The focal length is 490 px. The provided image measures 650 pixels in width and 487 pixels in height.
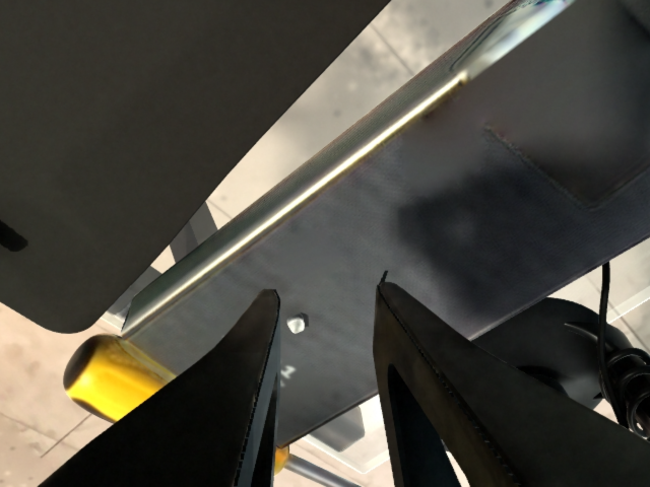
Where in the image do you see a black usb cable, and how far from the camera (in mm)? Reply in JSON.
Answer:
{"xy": [599, 344], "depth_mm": 216}

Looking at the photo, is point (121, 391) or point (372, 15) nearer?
point (372, 15)

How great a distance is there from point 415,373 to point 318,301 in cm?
10.8

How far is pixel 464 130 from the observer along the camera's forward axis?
0.15m

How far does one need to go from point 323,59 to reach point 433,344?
0.387ft

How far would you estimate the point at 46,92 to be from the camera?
159mm

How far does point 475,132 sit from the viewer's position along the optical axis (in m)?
0.15

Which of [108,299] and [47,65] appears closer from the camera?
[47,65]

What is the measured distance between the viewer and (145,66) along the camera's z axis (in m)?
0.16

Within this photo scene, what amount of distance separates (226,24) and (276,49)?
0.057 ft

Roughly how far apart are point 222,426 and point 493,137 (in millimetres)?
132

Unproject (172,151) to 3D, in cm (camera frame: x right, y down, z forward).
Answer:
(-5.5, -3.3, 17.3)

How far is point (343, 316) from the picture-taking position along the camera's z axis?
7.34 inches

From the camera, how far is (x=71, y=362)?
19.4 centimetres

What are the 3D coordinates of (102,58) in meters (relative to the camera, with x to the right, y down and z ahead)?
(-0.072, -0.060, 0.155)

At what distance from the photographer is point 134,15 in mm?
150

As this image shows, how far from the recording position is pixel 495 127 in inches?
6.02

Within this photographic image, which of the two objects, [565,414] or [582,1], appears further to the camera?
[582,1]
